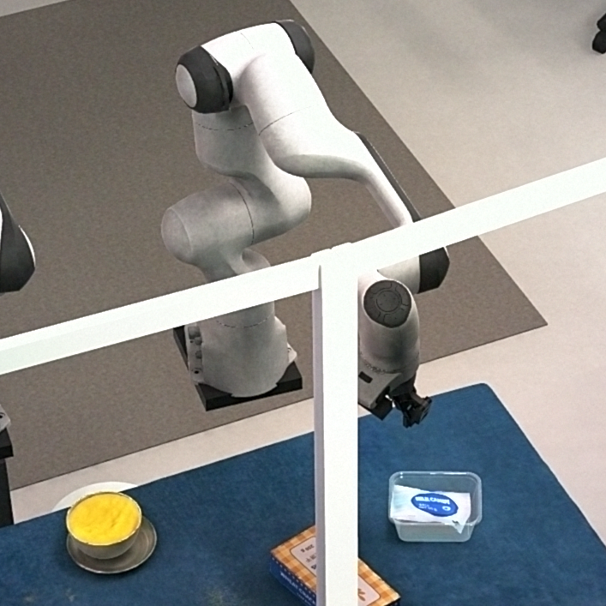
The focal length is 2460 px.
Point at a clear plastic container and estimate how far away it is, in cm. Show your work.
Pixel: (455, 481)
Endpoints: (388, 506), (481, 506)
Apparent size = 481 - 388 = 93 px
Physical size ≈ 14.7 cm
Distance from the camera = focal length × physical size / apparent size = 2460 × 14.7 / 93 = 388.8 cm
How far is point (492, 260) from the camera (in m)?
5.566
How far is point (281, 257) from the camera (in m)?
5.578
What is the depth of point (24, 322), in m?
5.407
